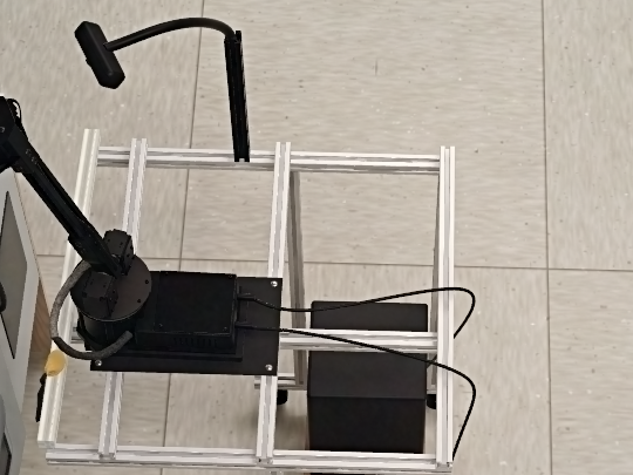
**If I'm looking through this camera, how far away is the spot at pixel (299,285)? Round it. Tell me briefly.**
3.0 metres from the camera.

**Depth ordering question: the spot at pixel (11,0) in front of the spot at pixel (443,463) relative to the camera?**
No

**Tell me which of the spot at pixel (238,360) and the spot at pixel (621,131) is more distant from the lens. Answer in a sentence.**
The spot at pixel (621,131) is further.

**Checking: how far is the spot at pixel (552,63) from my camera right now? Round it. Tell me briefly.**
Roughly 3.7 metres from the viewpoint.

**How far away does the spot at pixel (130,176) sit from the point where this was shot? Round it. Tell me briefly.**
2.7 metres.

